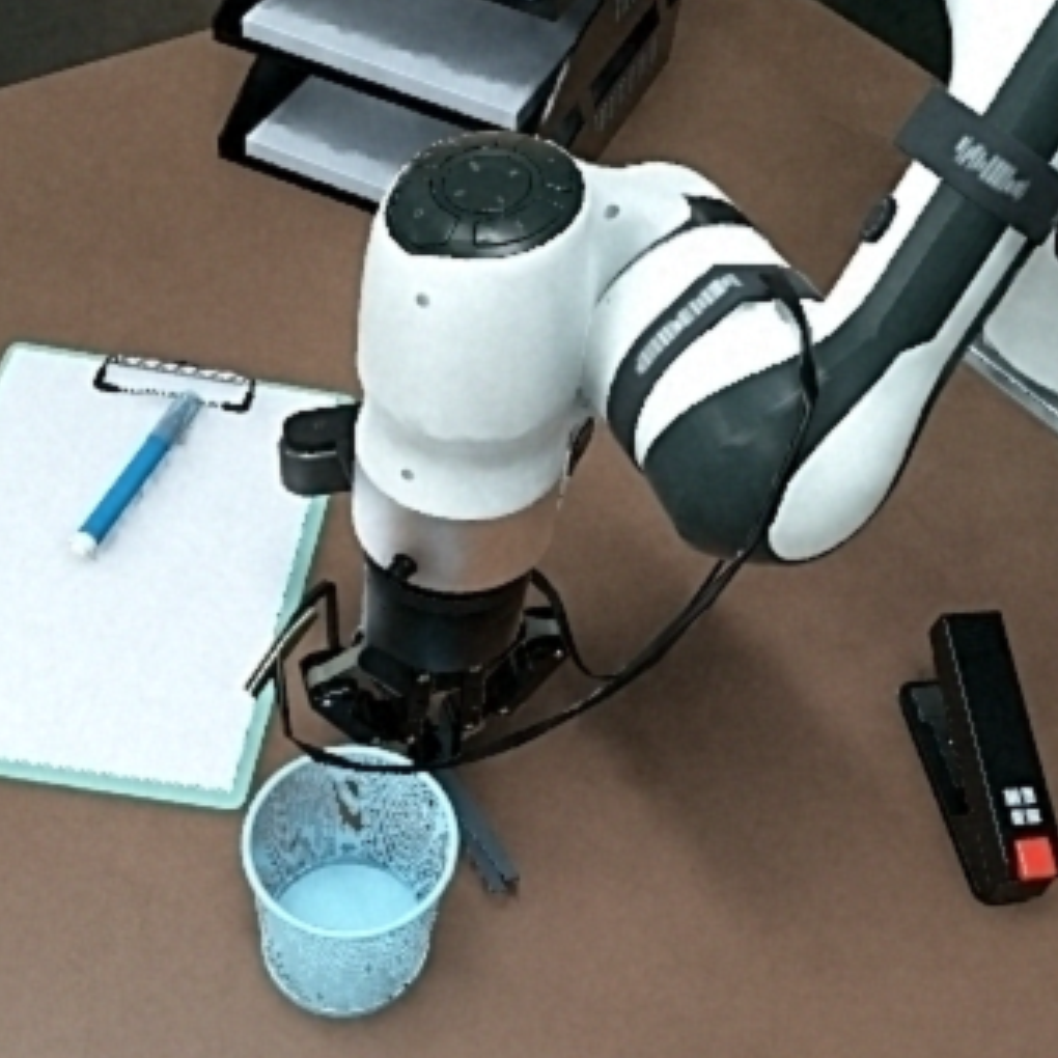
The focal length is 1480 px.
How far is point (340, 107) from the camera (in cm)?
115.7
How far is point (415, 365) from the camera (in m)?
0.534
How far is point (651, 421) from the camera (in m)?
0.550
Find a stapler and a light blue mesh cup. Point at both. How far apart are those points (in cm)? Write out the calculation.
Stapler: at (994, 838), depth: about 76.3 cm
Light blue mesh cup: at (331, 910), depth: about 73.2 cm
Offset in the image plane: about 33.8 cm
Depth offset = 76.3 - 73.2 = 3.1 cm
Straight-line distance = sqrt(offset in the image plane^2 + depth offset^2) = sqrt(33.8^2 + 3.1^2) = 33.9 cm
